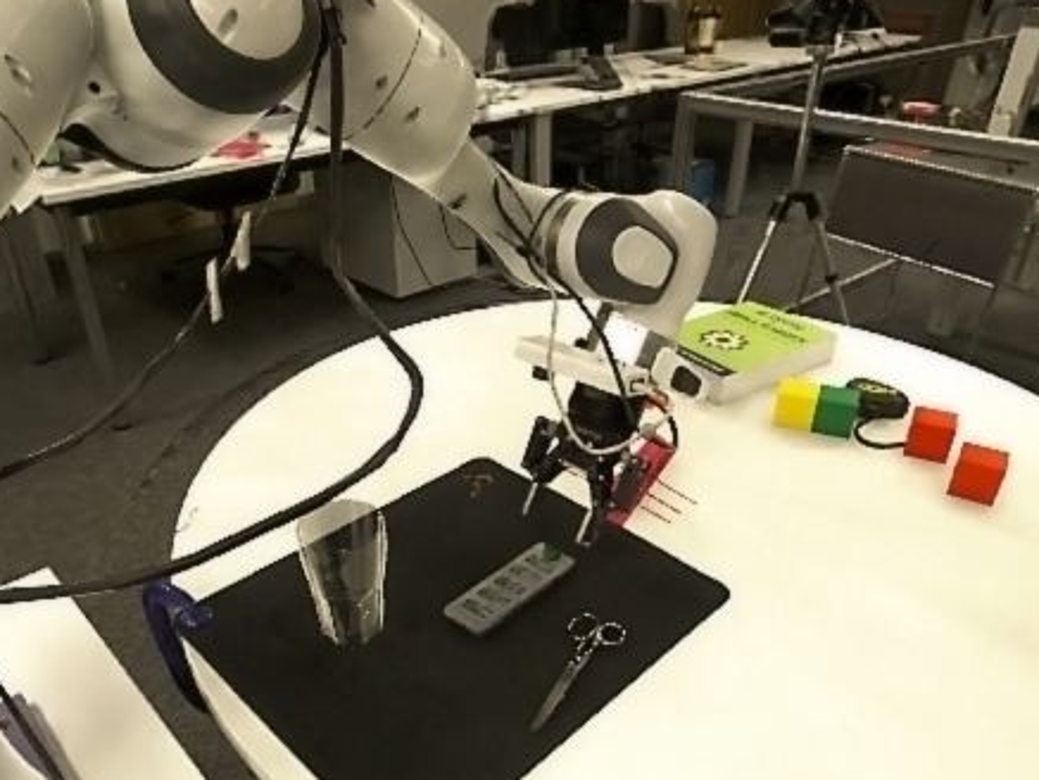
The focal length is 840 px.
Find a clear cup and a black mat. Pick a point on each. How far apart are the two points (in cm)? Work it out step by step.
Clear cup: at (355, 593), depth ≈ 74.1 cm
Black mat: at (405, 726), depth ≈ 70.4 cm
Offset in the image plane ≈ 11.6 cm
Depth offset = 74.1 − 70.4 = 3.7 cm
Total distance = √(offset in the image plane² + depth offset²) = √(11.6² + 3.7²) = 12.2 cm
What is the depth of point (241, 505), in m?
0.98
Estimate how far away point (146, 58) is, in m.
0.46
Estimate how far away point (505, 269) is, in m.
0.84
